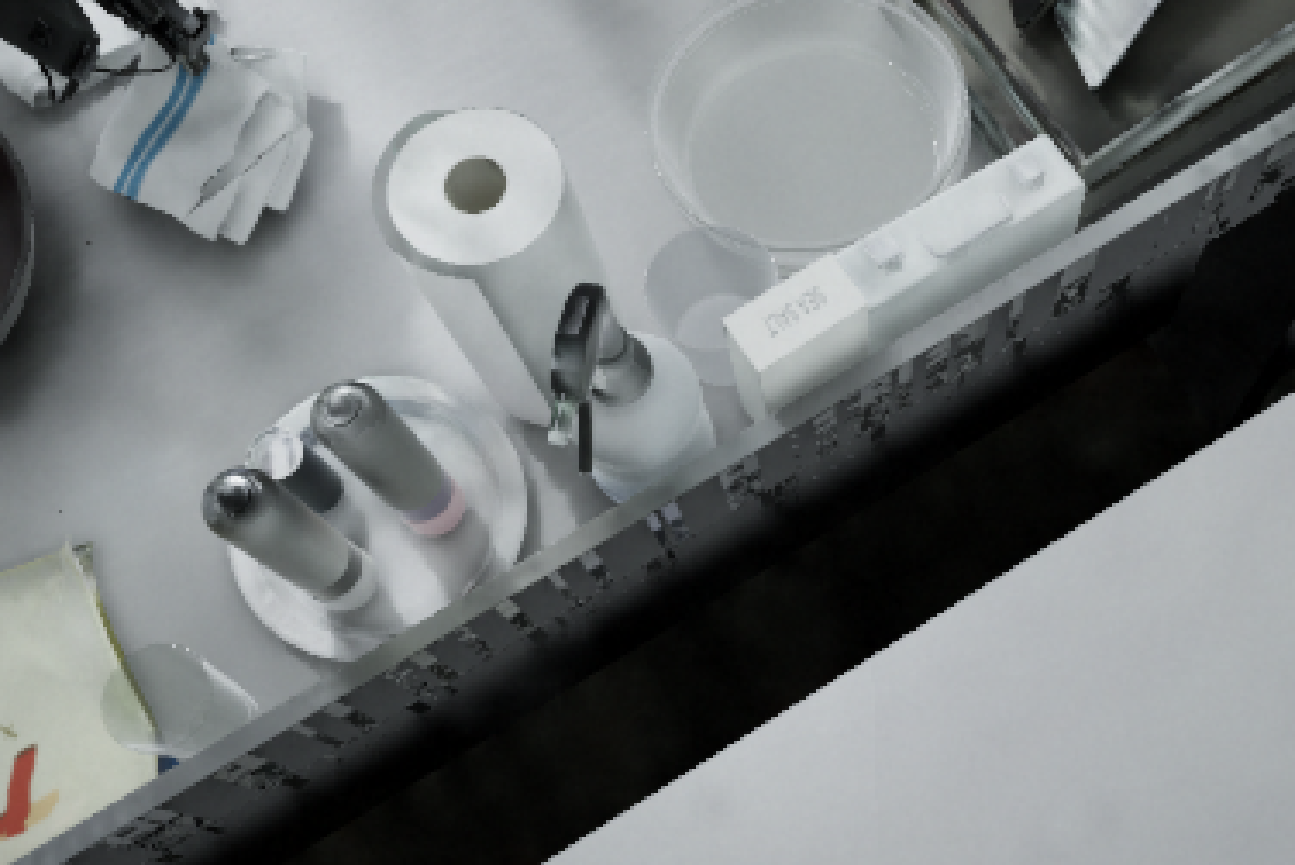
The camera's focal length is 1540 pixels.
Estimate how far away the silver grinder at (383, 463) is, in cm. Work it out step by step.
Real span: about 4.6 cm
Opposite edges: (365, 482), (413, 434)
Apparent span = sqrt((413 - 365)^2 + (482 - 434)^2) = 68 px
Depth = focal length * real span / apparent span = 1540 * 4.6 / 68 = 104.2 cm
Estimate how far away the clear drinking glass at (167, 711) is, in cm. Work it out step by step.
Real span: about 8.0 cm
Opposite edges: (129, 750), (213, 666)
Apparent span = sqrt((213 - 129)^2 + (750 - 666)^2) = 119 px
Depth = focal length * real span / apparent span = 1540 * 8.0 / 119 = 103.5 cm
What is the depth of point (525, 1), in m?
1.347
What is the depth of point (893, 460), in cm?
193.0
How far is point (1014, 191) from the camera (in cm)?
114.8
